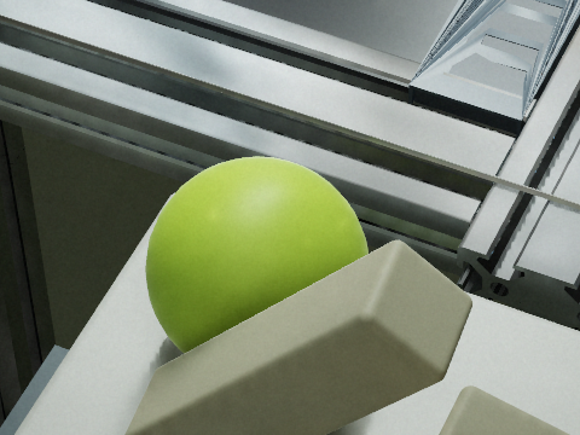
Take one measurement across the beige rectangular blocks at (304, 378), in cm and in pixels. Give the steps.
Real size ≈ 4.1 cm
Edges: (267, 309), (333, 431)
Apparent size = √((333 − 267)² + (431 − 309)²) = 139 px
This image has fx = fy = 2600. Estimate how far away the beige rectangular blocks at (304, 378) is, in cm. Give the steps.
Depth = focal length × real size ÷ apparent size = 2600 × 4.1 ÷ 139 = 76.7 cm
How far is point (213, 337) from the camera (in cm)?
76.1
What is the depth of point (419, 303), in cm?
68.9
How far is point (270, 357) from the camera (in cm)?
71.1
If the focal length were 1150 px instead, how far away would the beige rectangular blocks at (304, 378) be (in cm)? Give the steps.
Depth = focal length × real size ÷ apparent size = 1150 × 4.1 ÷ 139 = 33.9 cm
